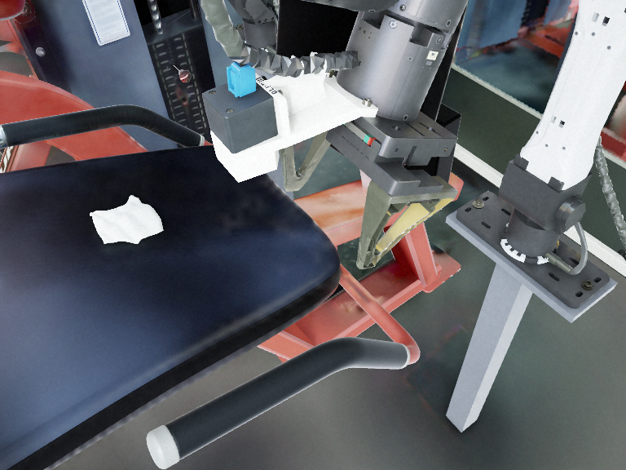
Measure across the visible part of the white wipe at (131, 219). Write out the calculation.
Actual span ≈ 8.3 cm
Opposite edges: (98, 234), (154, 210)
Span in the image = √((154 - 98)² + (234 - 210)²) = 61 px
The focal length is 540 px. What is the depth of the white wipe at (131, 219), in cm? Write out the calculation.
Depth = focal length × actual span / span in the image = 540 × 8.3 / 61 = 73.5 cm
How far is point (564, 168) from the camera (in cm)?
55.3
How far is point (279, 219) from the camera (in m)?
0.802
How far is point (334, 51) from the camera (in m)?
0.728
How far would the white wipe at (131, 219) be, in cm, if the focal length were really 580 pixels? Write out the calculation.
Depth = focal length × actual span / span in the image = 580 × 8.3 / 61 = 78.9 cm
